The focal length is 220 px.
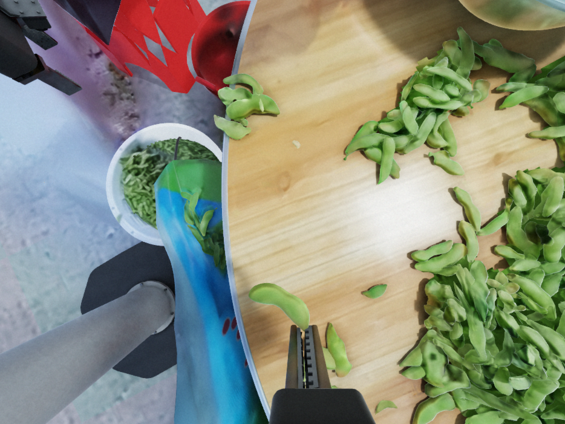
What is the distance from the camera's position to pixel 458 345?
198mm

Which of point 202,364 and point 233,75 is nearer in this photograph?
point 233,75

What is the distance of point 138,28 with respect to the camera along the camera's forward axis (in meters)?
0.691

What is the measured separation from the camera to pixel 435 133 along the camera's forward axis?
0.679 ft

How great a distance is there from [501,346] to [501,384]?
0.102 ft

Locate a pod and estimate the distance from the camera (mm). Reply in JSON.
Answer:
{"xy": [276, 294], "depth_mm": 122}

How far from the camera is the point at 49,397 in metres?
0.475

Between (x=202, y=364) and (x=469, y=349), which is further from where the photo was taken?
(x=202, y=364)

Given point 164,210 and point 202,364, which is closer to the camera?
point 202,364

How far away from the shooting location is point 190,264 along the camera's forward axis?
1.091 ft

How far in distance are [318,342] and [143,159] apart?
2.786 ft

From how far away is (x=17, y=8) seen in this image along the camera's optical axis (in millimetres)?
285

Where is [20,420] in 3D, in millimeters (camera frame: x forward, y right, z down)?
(427, -468, 372)

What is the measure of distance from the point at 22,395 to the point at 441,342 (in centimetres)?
70.2

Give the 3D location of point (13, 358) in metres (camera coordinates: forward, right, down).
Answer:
(0.473, -0.535, 0.290)

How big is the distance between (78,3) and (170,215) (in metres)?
0.745

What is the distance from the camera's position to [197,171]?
34.9 centimetres

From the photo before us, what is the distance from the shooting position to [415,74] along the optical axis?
0.686 ft
